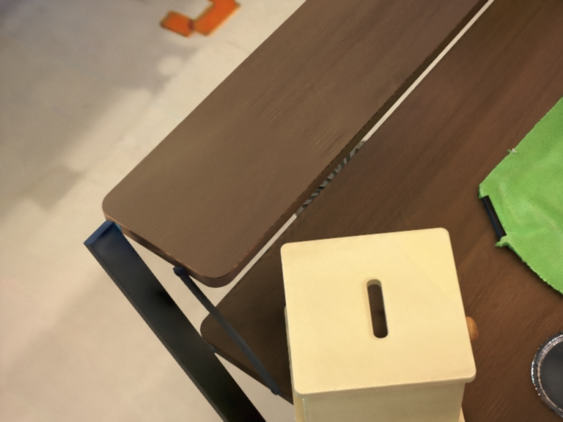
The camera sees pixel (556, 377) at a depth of 107.0 cm.
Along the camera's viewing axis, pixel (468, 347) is 97.2 cm out.
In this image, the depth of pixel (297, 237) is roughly 118.2 cm.
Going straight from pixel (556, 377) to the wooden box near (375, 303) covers 17.6 cm.
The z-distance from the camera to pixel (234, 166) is 107.7 cm.
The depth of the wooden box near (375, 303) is 109.7 cm.
